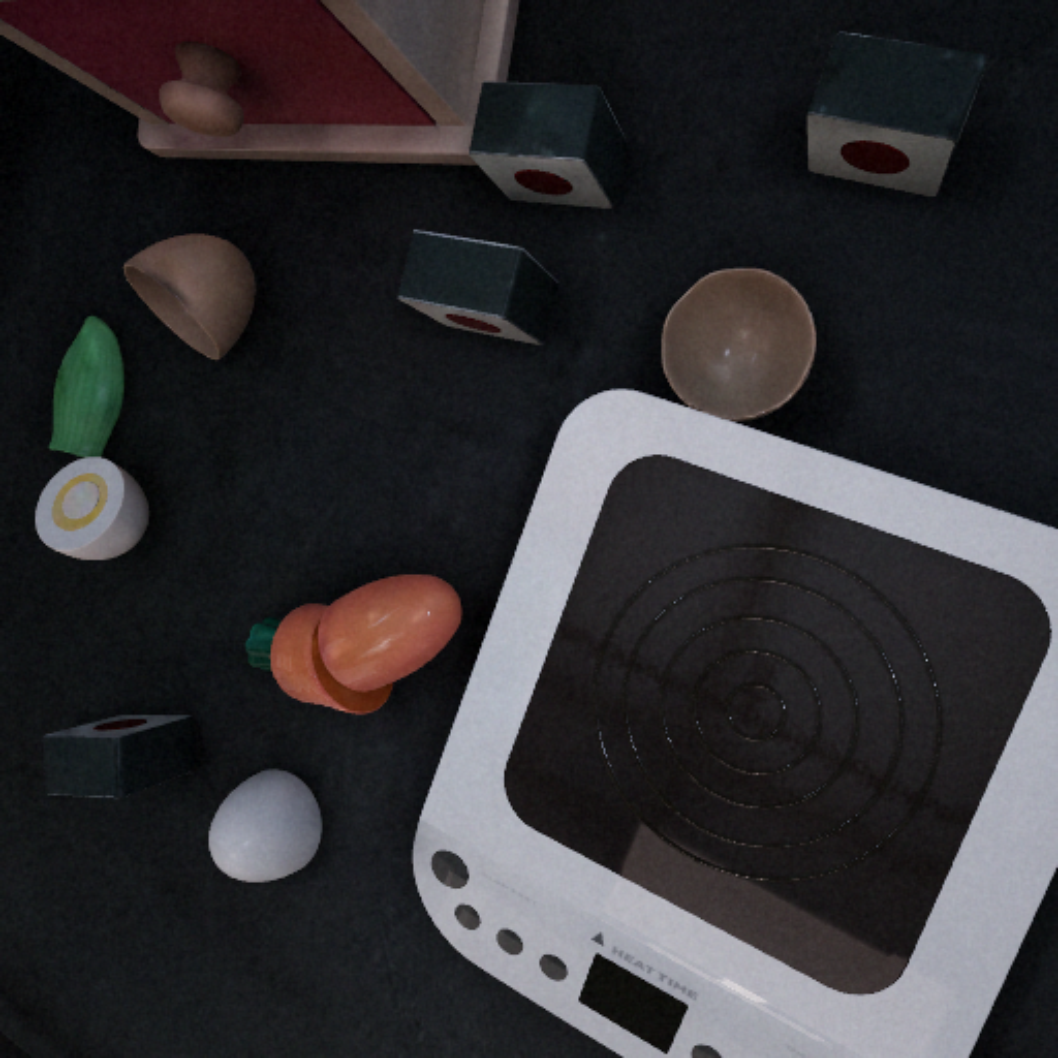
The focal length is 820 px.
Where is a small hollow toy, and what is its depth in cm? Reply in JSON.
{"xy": [722, 350], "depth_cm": 24.8}
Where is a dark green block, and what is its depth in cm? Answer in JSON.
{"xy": [910, 129], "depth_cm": 20.1}
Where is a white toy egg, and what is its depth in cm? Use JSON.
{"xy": [257, 833], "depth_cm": 27.6}
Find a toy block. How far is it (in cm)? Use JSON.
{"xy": [122, 763], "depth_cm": 28.4}
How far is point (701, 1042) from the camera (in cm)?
22.5
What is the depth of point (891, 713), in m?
0.203
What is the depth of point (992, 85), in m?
0.227
